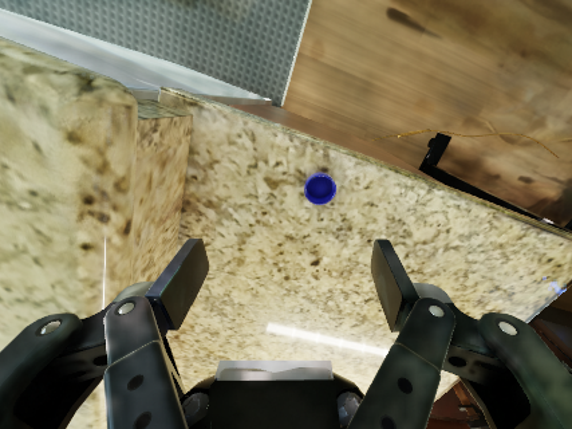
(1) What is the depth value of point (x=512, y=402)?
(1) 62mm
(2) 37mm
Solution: (1)
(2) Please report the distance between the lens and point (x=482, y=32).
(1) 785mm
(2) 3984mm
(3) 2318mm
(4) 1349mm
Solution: (1)
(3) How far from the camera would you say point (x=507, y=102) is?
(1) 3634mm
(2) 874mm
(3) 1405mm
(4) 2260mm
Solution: (2)
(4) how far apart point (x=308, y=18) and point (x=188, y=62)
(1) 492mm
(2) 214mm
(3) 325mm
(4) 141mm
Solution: (1)
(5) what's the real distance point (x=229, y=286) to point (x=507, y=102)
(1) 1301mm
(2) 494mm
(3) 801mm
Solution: (1)
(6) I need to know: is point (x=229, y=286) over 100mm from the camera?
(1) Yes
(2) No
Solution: (1)
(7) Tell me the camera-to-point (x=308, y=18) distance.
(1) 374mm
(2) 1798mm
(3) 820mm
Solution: (3)
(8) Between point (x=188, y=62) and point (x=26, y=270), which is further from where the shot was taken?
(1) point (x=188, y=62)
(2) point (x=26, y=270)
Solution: (1)
